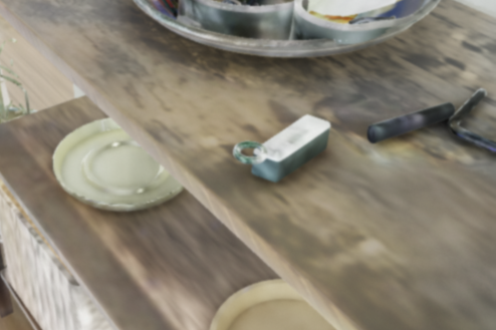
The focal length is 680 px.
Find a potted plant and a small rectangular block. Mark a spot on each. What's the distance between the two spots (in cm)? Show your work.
Potted plant: at (10, 114), depth ≈ 144.2 cm
Small rectangular block: at (292, 146), depth ≈ 42.3 cm
Offset across the image ≈ 42.2 cm
Depth offset = 144.2 − 42.3 = 101.9 cm
Total distance = √(offset across the image² + depth offset²) = √(42.2² + 101.9²) = 110.3 cm
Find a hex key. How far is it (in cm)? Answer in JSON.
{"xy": [469, 137], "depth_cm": 45.9}
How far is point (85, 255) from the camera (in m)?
0.836
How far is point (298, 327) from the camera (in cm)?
74.0
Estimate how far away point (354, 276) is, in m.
0.365
